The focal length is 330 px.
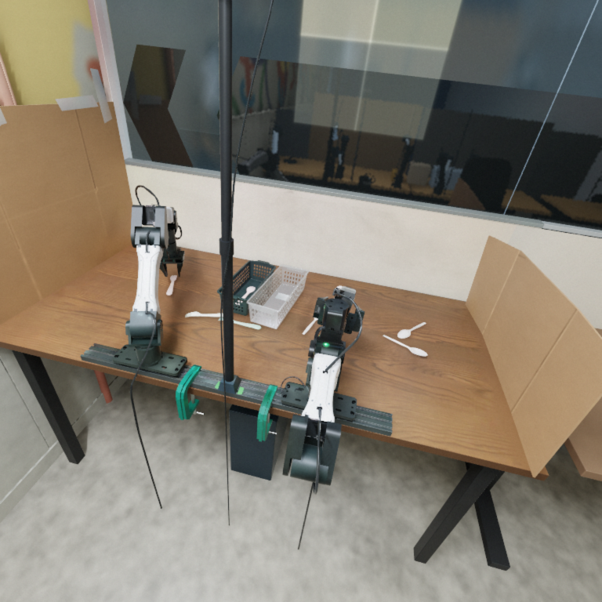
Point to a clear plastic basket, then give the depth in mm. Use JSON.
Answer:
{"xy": [272, 310], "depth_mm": 1126}

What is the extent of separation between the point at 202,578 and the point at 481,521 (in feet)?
3.713

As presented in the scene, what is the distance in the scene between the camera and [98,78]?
125.3cm

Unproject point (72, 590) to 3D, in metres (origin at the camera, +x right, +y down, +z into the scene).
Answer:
(-0.765, 0.970, 1.105)

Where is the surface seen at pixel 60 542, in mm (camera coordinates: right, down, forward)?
(-882, 885, 1211)

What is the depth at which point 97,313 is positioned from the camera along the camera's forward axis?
1162 mm

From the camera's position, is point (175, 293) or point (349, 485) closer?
point (175, 293)

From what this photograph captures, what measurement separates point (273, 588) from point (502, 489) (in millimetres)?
1119

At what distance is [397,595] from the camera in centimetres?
118.1

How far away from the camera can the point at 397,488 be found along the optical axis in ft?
4.917

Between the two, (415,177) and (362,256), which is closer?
(415,177)

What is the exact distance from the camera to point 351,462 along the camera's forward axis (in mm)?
1583

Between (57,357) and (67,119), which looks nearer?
(57,357)

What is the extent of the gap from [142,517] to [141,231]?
1.126 metres

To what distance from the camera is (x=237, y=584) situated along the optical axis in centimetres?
116.1

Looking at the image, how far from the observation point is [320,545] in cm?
128.6

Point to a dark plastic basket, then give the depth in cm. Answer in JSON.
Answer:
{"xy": [248, 282], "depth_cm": 142.5}

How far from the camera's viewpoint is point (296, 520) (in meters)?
1.350

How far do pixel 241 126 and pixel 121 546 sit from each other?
5.468 feet
